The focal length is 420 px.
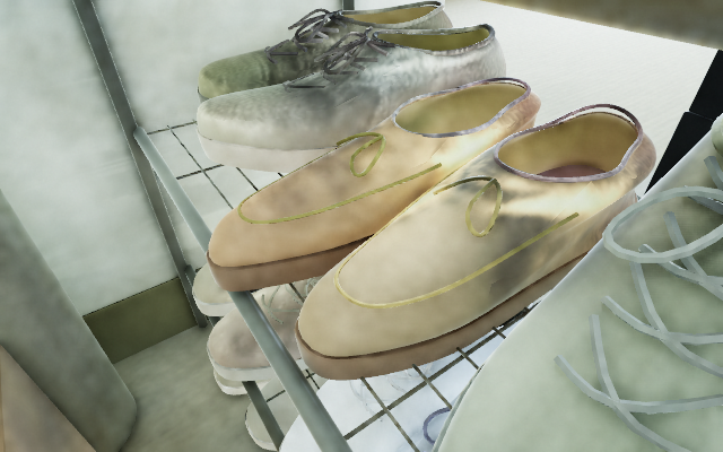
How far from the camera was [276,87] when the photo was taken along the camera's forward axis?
0.372 metres

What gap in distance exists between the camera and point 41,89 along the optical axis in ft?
1.300

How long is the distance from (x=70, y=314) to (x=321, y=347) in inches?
13.79

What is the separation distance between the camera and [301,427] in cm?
35.9

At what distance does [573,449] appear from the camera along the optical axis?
0.137 meters

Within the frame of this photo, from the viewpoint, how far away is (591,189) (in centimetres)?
23.7

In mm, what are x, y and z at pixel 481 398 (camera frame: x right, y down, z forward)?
(48, 69, 166)

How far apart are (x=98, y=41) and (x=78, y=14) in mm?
25

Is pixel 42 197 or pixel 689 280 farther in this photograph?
pixel 42 197

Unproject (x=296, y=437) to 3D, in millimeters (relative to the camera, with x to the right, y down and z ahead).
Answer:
(-55, 179, 353)

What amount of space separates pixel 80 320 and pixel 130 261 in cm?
10.8

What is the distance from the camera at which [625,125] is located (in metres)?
0.302

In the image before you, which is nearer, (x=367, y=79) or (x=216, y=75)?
(x=367, y=79)

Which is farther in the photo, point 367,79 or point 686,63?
point 686,63

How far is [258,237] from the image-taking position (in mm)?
250

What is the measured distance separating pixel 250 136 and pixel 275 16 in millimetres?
226

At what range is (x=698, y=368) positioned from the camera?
14.0 cm
